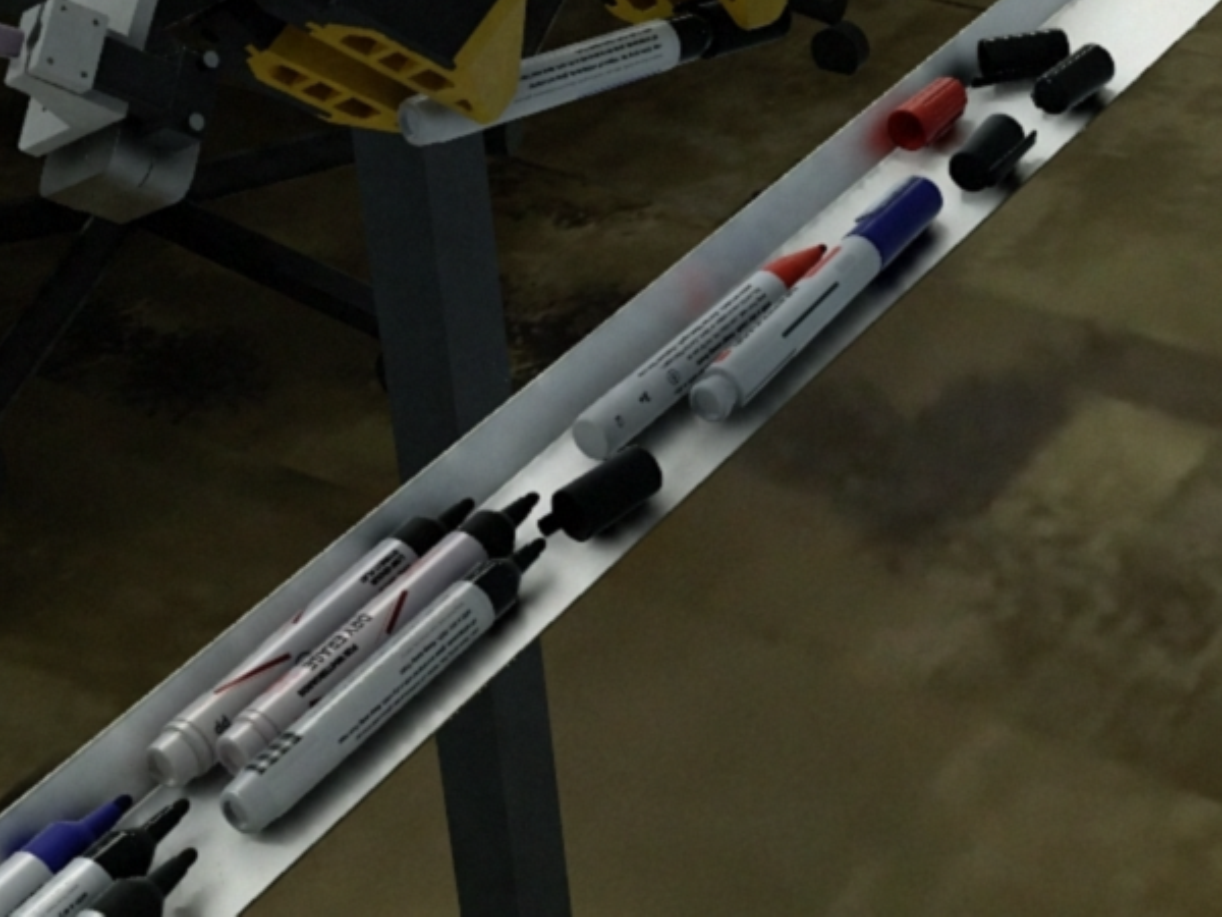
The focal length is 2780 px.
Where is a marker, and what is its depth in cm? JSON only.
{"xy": [328, 744], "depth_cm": 70.5}
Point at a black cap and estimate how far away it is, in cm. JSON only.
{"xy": [609, 500], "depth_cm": 78.8}
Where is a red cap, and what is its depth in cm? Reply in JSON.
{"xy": [917, 133], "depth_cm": 99.3}
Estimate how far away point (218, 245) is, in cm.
241.1
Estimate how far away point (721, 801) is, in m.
1.900
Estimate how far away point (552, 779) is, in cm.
145.6
